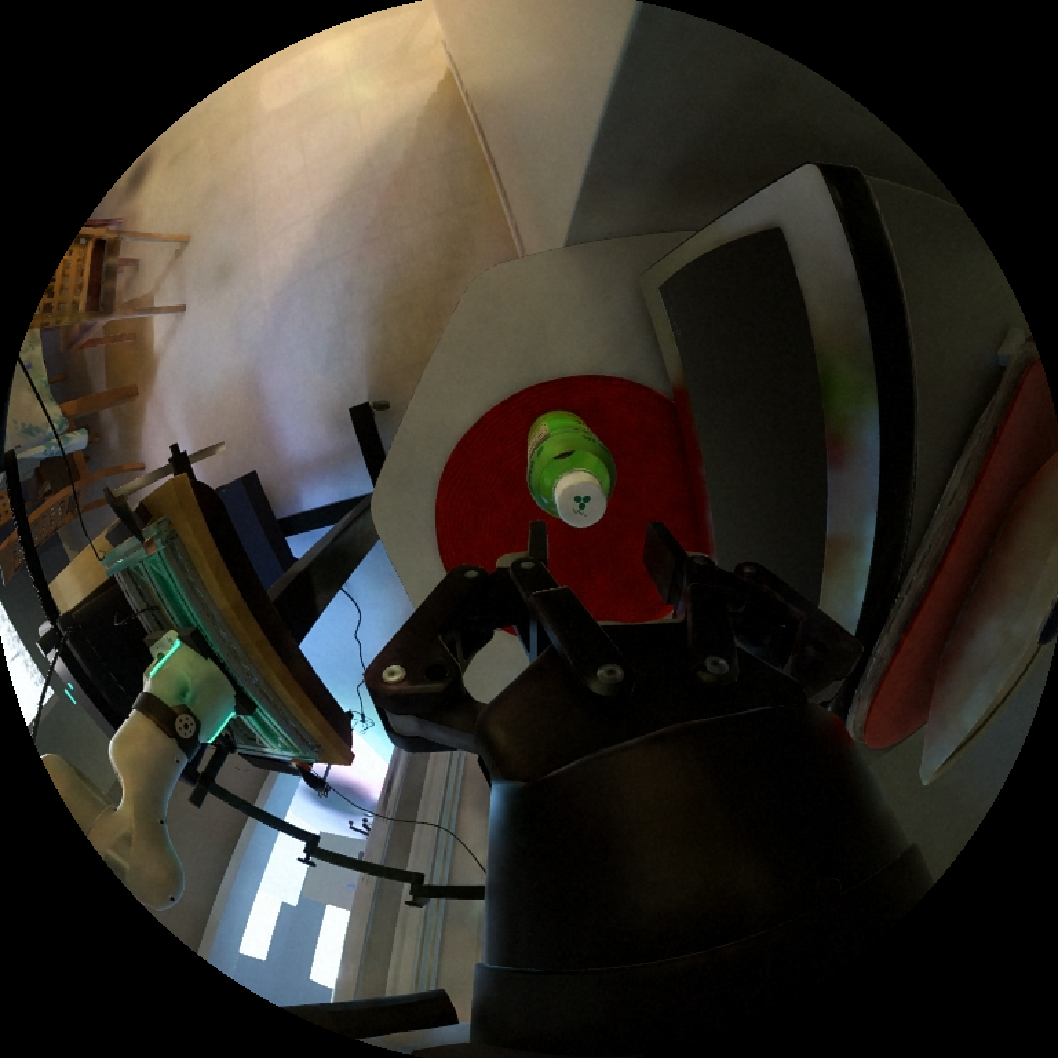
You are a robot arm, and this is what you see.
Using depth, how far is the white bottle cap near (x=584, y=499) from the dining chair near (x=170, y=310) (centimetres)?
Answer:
roughly 177.9 cm
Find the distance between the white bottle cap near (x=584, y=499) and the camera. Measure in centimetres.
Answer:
I'd say 21.4 cm.
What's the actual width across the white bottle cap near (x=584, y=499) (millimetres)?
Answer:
About 30 mm.
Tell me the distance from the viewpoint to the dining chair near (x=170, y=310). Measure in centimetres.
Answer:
It's 78.6 cm away.
